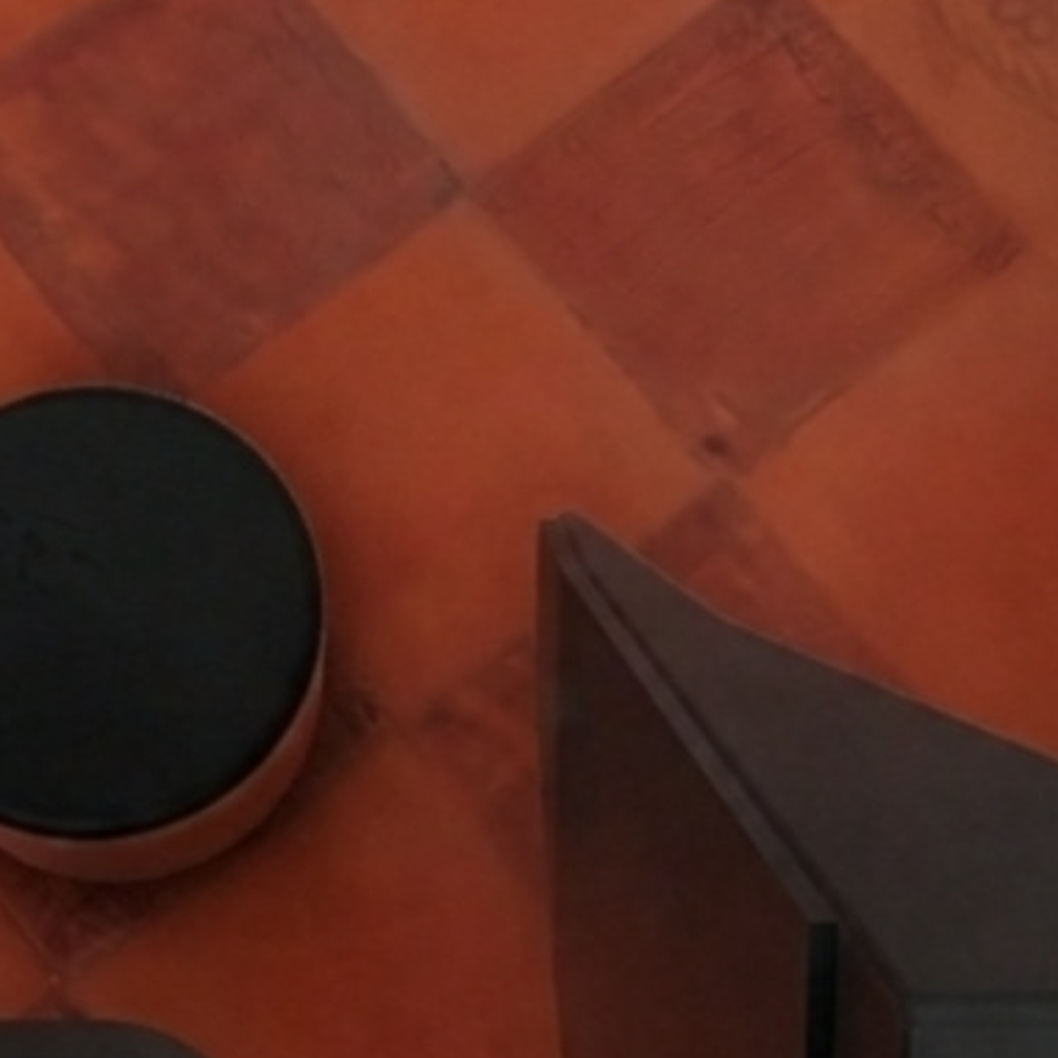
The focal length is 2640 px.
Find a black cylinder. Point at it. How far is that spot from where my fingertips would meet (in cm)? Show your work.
Where the fingertips would meet: at (118, 613), depth ≈ 16.1 cm
Black cylinder: at (131, 623), depth ≈ 16.2 cm
Forward = object depth − fingertip depth = 16.2 − 16.1 = 0.1 cm
Right of the fingertips ≈ 0.1 cm
Down from the fingertips ≈ 0.1 cm
Total distance = √(forward² + right² + down²) = √(0.1² + 0.1² + 0.1²) = 0.2 cm
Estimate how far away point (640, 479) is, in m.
0.19
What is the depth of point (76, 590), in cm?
16.3
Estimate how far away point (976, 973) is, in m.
0.09
